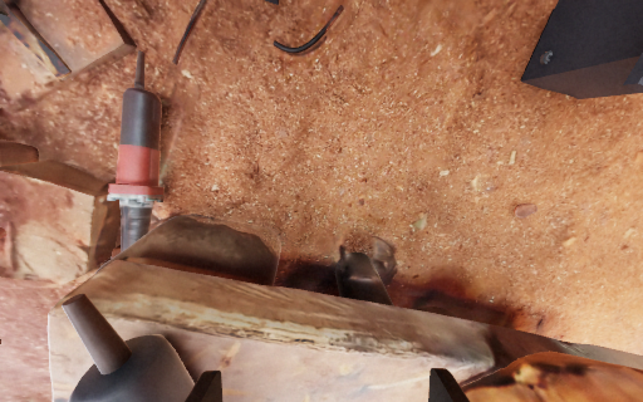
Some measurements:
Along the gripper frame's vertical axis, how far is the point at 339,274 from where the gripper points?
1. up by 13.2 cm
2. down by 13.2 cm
2
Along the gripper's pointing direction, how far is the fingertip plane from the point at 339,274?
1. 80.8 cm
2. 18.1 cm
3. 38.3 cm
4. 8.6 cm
3
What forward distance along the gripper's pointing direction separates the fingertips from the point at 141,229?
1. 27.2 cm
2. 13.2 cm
1
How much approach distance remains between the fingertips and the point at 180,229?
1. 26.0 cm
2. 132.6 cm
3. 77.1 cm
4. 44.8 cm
1
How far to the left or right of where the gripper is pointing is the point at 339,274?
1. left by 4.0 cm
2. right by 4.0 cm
2
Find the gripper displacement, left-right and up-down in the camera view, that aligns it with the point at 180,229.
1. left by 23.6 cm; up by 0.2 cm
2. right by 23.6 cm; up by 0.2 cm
1
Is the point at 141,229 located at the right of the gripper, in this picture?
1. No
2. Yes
1
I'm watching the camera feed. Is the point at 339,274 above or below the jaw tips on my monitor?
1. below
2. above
2
